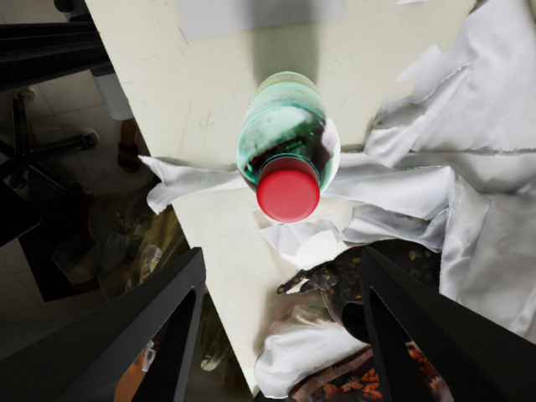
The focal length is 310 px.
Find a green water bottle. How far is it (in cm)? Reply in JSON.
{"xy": [278, 132], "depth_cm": 16.5}
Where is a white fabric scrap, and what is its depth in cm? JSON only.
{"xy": [286, 239], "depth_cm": 40.6}
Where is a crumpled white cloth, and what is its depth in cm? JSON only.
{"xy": [275, 368], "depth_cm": 49.8}
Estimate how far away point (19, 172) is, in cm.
129.7
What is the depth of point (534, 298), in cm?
32.6
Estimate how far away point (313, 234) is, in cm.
39.7
